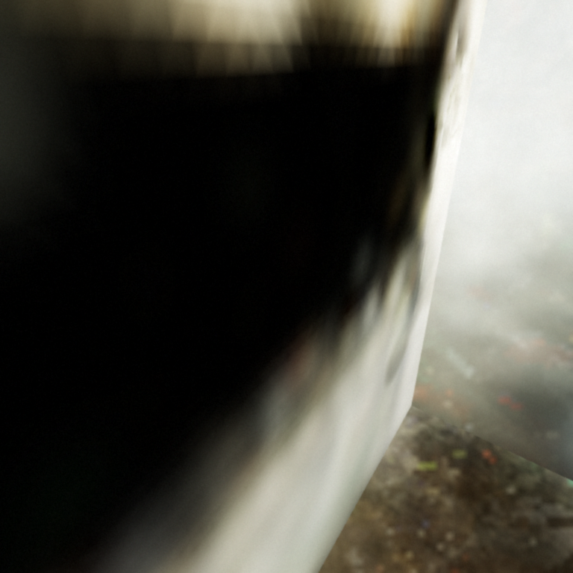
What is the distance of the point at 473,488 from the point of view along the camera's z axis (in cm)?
141.6

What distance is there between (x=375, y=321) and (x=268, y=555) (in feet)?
1.906

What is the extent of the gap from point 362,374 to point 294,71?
763 millimetres

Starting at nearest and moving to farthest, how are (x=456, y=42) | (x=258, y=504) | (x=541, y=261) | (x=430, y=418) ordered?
(x=258, y=504), (x=456, y=42), (x=541, y=261), (x=430, y=418)

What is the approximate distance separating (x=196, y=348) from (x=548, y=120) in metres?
1.143

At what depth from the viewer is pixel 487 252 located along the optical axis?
4.122 ft

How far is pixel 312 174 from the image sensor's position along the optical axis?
52.7 cm

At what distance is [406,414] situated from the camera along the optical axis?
1.721 metres

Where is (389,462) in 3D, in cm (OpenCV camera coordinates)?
(42.6, 72.4, 151.4)

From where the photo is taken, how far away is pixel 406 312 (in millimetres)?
1189

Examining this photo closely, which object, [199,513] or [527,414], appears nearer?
[199,513]

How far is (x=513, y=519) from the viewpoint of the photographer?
4.319 ft

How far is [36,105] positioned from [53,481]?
30.6cm

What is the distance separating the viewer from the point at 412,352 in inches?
57.19

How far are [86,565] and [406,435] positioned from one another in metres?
1.490

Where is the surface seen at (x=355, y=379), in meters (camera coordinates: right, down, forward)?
(0.178, 0.240, 0.948)

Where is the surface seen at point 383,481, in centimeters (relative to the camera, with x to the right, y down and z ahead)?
(38.0, 76.7, 144.3)

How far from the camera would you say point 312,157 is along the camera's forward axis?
515mm

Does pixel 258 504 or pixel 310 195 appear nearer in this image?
pixel 310 195

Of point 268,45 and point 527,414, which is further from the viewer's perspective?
point 527,414

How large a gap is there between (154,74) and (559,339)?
143.7 cm

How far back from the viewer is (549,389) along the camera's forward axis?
1335 millimetres

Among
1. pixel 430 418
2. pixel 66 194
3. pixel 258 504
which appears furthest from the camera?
pixel 430 418
